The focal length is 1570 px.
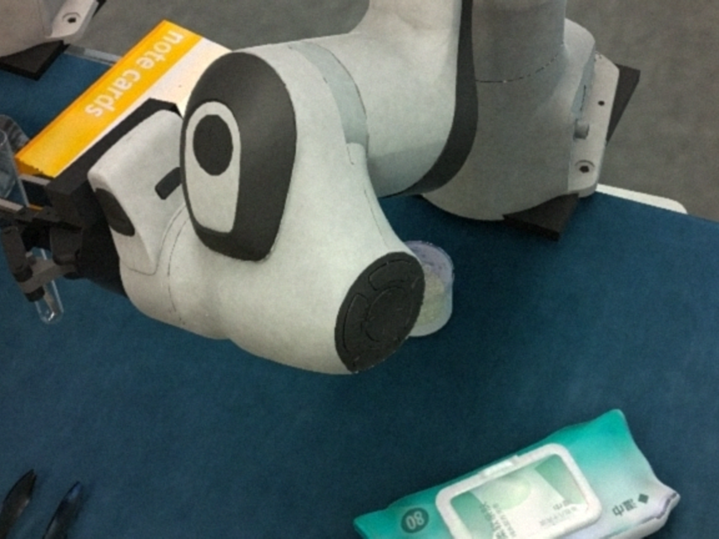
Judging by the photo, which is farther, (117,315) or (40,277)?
(117,315)

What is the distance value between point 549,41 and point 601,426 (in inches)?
11.41

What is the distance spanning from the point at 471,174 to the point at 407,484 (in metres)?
0.267

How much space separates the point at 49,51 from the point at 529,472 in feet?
2.067

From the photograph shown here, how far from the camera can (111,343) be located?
1.231m

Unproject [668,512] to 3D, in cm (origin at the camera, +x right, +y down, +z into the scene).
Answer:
(21.3, 16.7, 107.8)

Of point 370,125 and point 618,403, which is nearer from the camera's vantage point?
point 370,125

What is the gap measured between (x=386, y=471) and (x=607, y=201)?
315 millimetres

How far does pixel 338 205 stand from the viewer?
822 millimetres

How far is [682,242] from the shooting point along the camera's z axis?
1.266 metres

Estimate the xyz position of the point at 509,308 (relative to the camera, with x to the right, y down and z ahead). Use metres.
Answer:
(0.118, 0.031, 1.232)

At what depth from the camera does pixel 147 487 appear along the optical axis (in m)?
1.146

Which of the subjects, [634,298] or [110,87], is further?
[110,87]

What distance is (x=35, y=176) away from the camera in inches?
42.16

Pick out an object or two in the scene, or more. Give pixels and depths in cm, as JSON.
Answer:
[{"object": "glass test tube", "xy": [5, 165], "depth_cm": 103.3}]

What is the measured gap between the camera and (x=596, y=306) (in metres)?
1.229

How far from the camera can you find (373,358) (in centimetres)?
84.9

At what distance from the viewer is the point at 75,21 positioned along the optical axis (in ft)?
4.783
